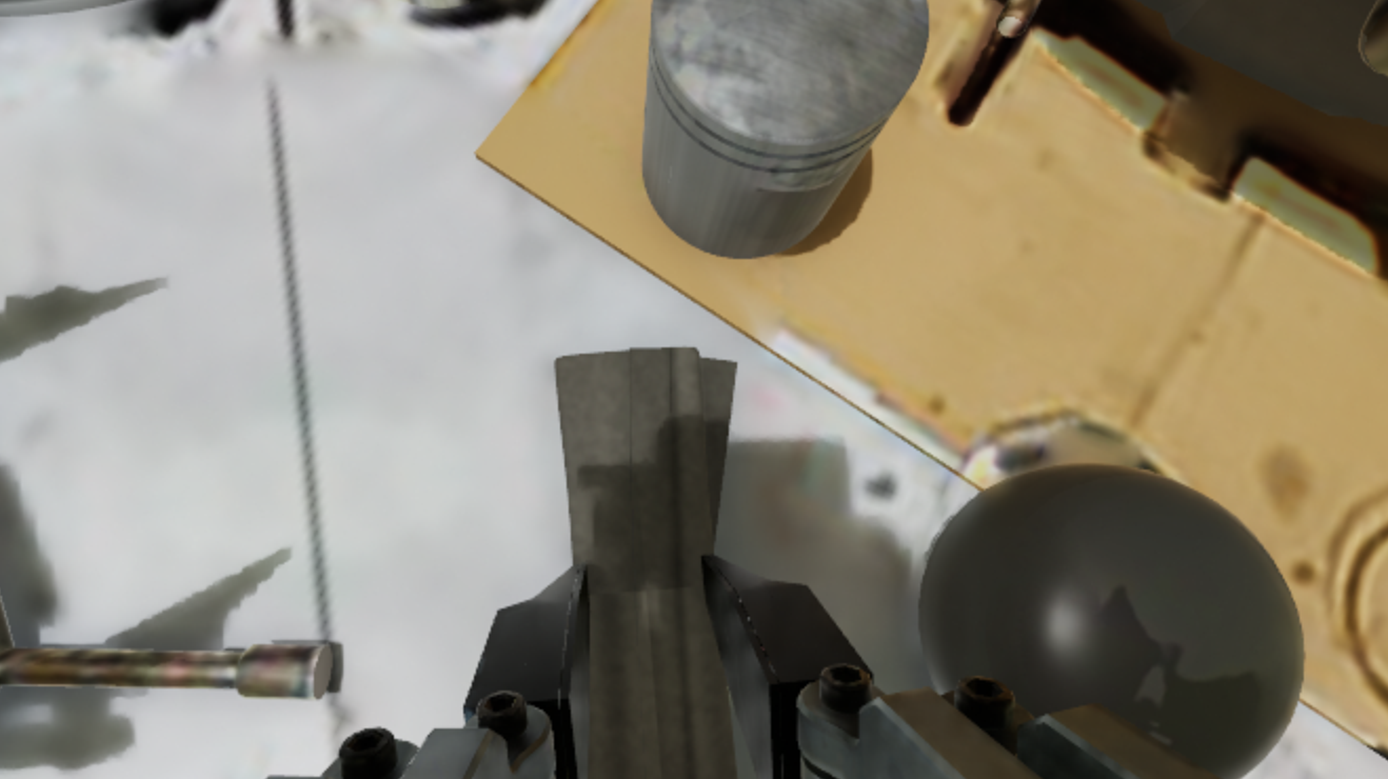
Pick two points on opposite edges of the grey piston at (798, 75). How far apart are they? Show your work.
True size ≈ 5.1 cm
Edge pixels: (646, 65), (911, 83)
Size in the image = √((911 − 646)² + (83 − 65)²) = 266 px
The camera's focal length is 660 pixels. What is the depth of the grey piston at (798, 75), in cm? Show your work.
Depth = focal length × true size / size in the image = 660 × 5.1 / 266 = 12.7 cm
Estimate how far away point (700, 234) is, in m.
0.169
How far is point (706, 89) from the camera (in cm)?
12.3
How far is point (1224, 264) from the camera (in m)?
0.180
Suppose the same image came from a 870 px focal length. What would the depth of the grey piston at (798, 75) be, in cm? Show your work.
Depth = focal length × true size / size in the image = 870 × 5.1 / 266 = 16.7 cm
